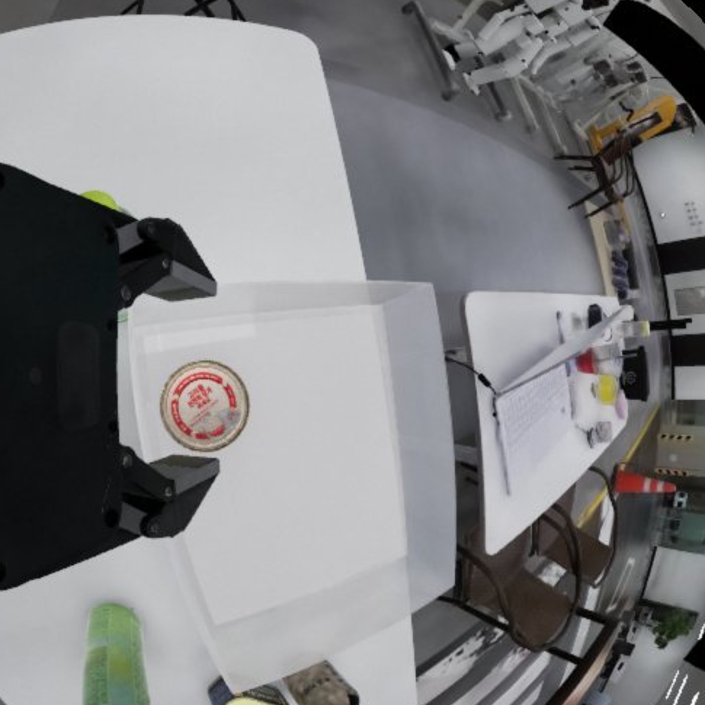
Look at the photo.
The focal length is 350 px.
Prompt: I need to center on the red-capped bottle at <310, 683>. Shift left or right?
Response: Right

Prompt: How deep is the round can at <186, 400> relative to the fingertips, in the gripper's pointing direction, in inches?
Response: 3.5 inches

Prompt: Measure the gap from the fingertips to pixel <189, 374>. In inches, please.
Response: 4.5 inches

